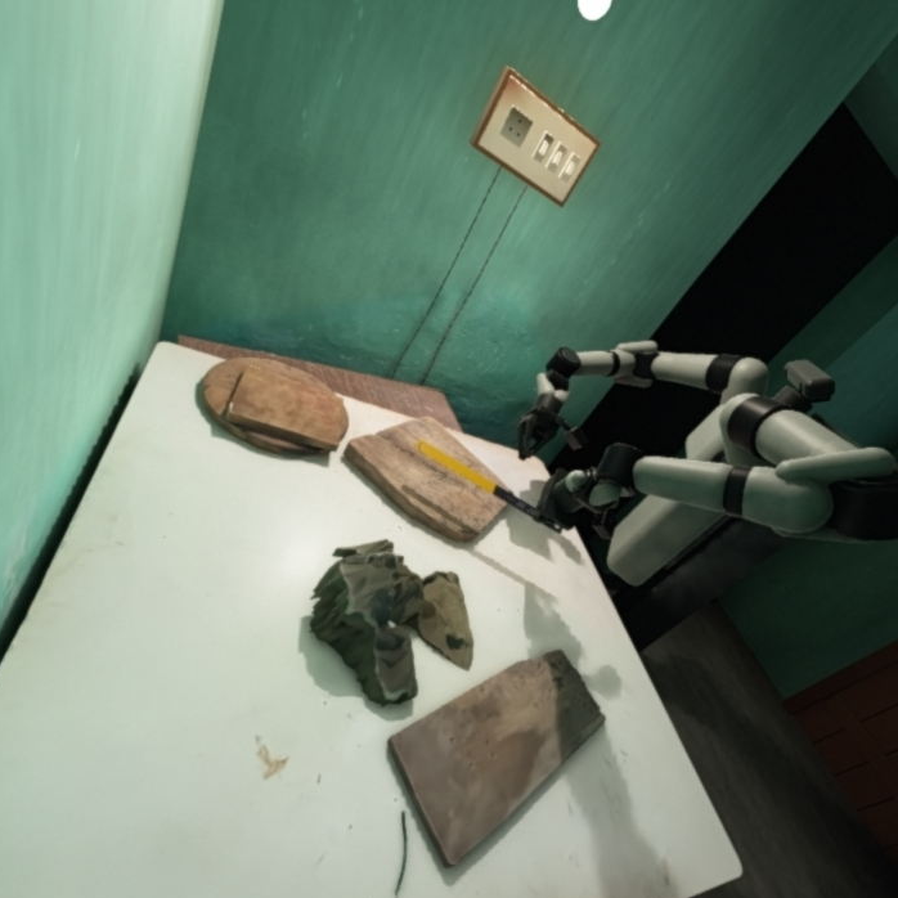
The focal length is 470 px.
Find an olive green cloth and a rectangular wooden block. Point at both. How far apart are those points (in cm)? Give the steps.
Olive green cloth: at (354, 615), depth ≈ 60.1 cm
Rectangular wooden block: at (297, 409), depth ≈ 87.4 cm
Difference across the image ≈ 34.7 cm
Depth difference = 87.4 − 60.1 = 27.3 cm
Distance = √(difference across the image² + depth difference²) = √(34.7² + 27.3²) = 44.2 cm
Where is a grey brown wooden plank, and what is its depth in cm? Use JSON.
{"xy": [452, 757], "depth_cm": 59.0}
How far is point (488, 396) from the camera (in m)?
1.40
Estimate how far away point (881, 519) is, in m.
0.49
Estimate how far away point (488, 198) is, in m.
1.04
